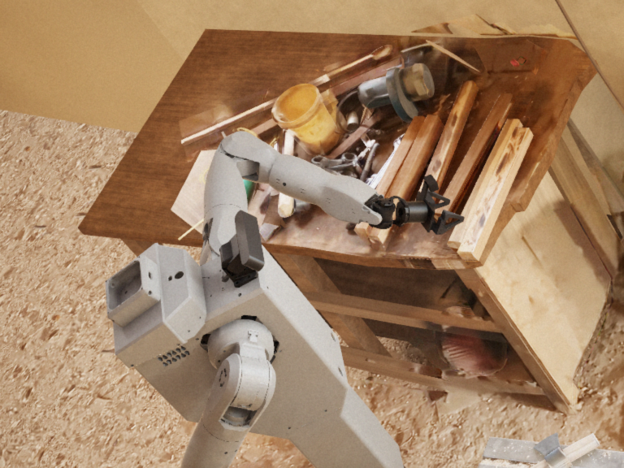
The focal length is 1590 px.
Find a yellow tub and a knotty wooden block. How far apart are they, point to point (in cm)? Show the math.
Yellow tub: at (309, 115), depth: about 483.5 cm
Knotty wooden block: at (443, 158), depth: about 459.6 cm
Gap across the image: about 41.4 cm
Depth gap = 483.5 - 459.6 = 23.9 cm
Total distance = sqrt(gap across the image^2 + depth gap^2) = sqrt(41.4^2 + 23.9^2) = 47.8 cm
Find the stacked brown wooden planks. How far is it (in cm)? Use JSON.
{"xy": [383, 188], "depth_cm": 460.8}
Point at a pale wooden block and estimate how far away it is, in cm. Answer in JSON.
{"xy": [492, 164], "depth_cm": 446.0}
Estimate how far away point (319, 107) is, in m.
4.855
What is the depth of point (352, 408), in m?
4.082
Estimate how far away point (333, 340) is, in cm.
398.2
